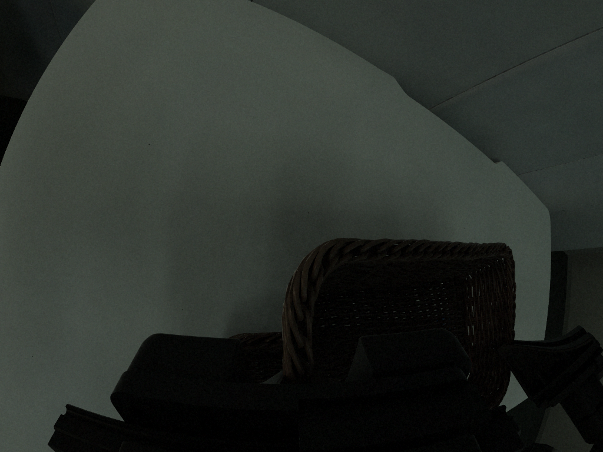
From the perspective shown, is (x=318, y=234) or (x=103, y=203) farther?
(x=318, y=234)

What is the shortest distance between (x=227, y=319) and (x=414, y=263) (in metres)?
0.20

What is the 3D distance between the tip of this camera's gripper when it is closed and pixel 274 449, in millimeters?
123

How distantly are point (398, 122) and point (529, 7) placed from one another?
11.56 inches

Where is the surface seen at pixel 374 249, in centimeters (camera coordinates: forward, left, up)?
(16.0, -4.2, -1.4)

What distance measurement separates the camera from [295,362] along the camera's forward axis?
0.410 ft

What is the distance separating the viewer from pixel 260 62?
1.122 ft

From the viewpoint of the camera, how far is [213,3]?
0.32 meters

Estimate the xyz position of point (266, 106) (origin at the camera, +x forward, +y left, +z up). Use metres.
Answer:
(0.339, 0.044, 0.149)

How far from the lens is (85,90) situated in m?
0.24

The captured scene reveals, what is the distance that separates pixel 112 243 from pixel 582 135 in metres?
0.88

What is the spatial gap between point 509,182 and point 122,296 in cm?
85.9

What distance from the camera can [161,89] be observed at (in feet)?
0.92

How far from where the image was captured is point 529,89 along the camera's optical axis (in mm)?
379

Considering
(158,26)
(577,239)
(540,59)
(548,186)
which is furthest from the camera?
(577,239)

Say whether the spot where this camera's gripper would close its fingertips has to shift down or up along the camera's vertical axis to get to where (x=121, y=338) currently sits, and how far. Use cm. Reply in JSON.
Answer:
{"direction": "down", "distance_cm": 2.8}

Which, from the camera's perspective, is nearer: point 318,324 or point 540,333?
point 318,324

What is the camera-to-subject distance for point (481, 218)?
53.9 centimetres

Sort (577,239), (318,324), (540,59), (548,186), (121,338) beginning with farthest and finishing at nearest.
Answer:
(577,239), (548,186), (540,59), (121,338), (318,324)

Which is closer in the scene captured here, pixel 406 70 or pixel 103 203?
pixel 103 203

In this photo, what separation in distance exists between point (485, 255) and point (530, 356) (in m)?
0.15

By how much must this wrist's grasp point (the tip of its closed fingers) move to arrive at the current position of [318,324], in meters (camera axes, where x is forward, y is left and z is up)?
(0.055, -0.015, 0.013)

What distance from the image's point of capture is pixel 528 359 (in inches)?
9.21

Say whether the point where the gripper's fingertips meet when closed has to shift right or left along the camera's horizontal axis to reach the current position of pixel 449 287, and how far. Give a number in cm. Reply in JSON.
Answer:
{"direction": "right", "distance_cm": 16.7}

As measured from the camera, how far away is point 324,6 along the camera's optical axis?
0.34m

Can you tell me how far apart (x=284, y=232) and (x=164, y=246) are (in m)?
0.13

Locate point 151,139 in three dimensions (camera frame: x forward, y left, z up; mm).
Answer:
(273, 161, 92)
